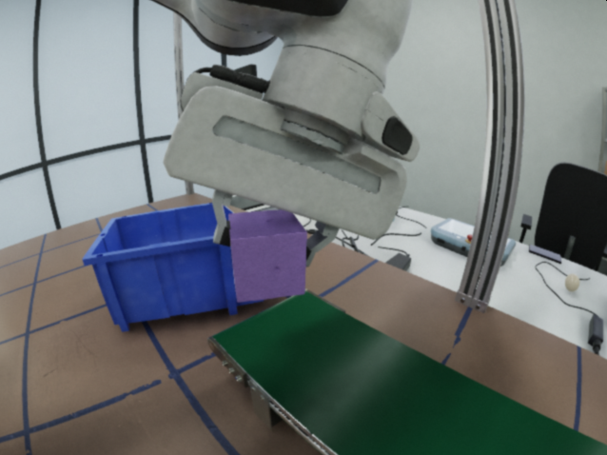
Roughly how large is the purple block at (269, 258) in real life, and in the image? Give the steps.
Physical span ≈ 8.0 cm
Opposite edges: (266, 210), (273, 297)
Span in the image = √((273 − 266)² + (297 − 210)²) = 87 px
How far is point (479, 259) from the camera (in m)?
0.39
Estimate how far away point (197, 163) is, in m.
0.20
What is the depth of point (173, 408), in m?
0.29
